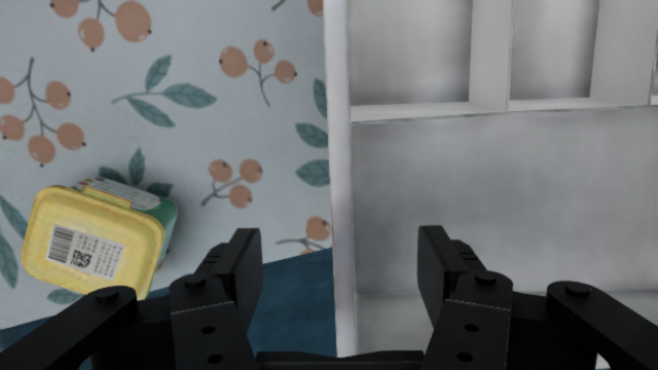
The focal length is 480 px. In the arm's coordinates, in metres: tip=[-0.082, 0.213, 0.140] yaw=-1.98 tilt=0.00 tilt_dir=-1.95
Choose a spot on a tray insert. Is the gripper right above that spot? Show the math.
Tray insert: at (624, 59)
Where the gripper would land: (339, 208)
Offset right in the picture ≈ 0.097 m
Offset up in the picture ≈ 0.061 m
Picture right, in the arm's axes = (cos(yaw), sin(yaw)) = (cos(-1.98), sin(-1.98)) = (-0.398, -0.917)
Picture up, in the arm's axes = (-sin(yaw), cos(yaw)) = (0.917, -0.398)
Move = offset right × picture right + offset up × picture up = 0.097 × (-0.398, -0.917) + 0.061 × (0.917, -0.398) = (0.017, -0.113) m
Goal = tip + move = (-0.082, 0.213) + (0.017, -0.113) = (-0.065, 0.100) m
Length of the move = √(0.017² + (-0.113)²) = 0.114 m
Lined up (within 0.02 m)? 0.114 ≥ 0.02, so no
